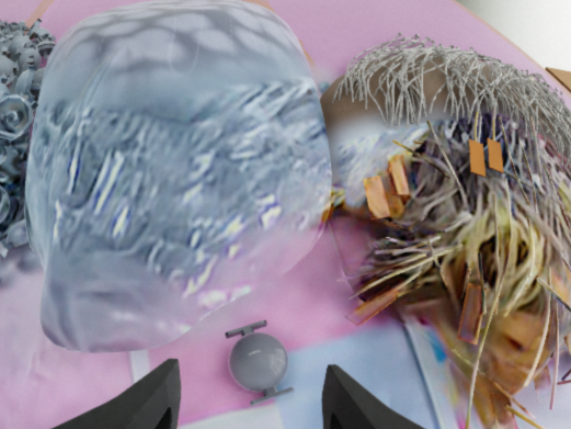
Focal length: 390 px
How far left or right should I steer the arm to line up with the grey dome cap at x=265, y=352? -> Should be 0.4 cm to the right.
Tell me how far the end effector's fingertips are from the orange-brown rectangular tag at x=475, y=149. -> About 16.1 cm from the orange-brown rectangular tag at x=475, y=149.
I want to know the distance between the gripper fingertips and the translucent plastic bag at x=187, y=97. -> The fingertips are 10.4 cm from the translucent plastic bag at x=187, y=97.
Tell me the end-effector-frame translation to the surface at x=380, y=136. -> The hand-frame displacement from the fingertips to the surface at x=380, y=136 is 6.9 cm to the right, 5.8 cm up and 12.4 cm forward.
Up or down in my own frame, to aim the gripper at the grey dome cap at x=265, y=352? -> To aim directly at the grey dome cap at x=265, y=352, the end effector must shift, in its own frame, down.
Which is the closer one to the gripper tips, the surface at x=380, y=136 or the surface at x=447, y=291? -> Nearer: the surface at x=447, y=291
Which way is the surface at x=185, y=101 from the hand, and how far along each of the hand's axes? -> About 2.6 cm to the left, 7.7 cm up and 6.1 cm forward.
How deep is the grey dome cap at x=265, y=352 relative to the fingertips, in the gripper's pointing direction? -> 2.8 cm.
